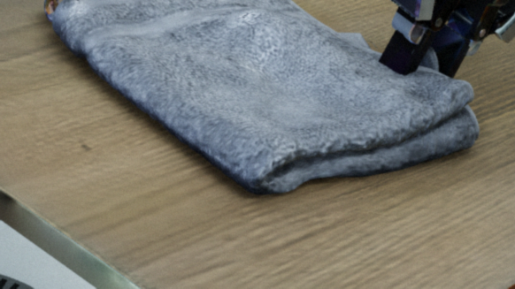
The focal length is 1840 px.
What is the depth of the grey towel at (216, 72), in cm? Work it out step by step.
Actual size ≈ 23.1 cm
Opposite edges: (44, 7), (441, 157)
Size in the image = √((441 − 44)² + (157 − 7)²) = 424 px
Distance = focal length × actual size / size in the image = 1840 × 23.1 / 424 = 100.2 cm
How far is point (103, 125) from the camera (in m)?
0.95
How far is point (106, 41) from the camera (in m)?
0.98
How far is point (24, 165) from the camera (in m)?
0.89
